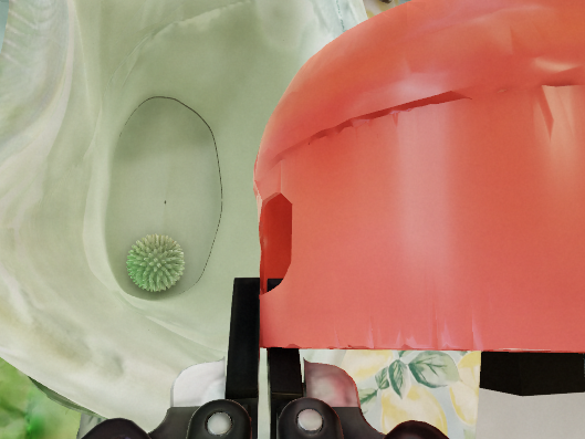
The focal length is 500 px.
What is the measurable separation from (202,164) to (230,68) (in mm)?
96

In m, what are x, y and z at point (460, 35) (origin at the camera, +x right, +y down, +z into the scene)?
(0.029, -0.032, 0.090)

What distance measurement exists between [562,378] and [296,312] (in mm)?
1277

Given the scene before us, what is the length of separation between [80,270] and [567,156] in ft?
0.701

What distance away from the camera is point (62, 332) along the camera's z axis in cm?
17.2

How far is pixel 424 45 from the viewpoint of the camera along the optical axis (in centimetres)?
9.2

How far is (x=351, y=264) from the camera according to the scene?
91 mm

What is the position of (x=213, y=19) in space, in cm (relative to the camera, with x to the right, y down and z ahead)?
(-5.3, -13.4, 32.9)

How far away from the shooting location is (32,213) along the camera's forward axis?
0.203 metres

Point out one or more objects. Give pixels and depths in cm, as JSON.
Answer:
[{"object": "green spiky ball", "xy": [146, 259], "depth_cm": 36.1}]

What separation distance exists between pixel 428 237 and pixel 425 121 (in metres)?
0.021

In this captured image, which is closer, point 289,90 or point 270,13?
point 289,90

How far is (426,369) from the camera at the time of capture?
1.668ft

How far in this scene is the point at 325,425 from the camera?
96mm

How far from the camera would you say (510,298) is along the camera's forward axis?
0.077 m

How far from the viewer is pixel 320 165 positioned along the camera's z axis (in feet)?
0.331

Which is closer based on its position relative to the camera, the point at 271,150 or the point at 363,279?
the point at 363,279

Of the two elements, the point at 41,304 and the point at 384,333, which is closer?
the point at 384,333
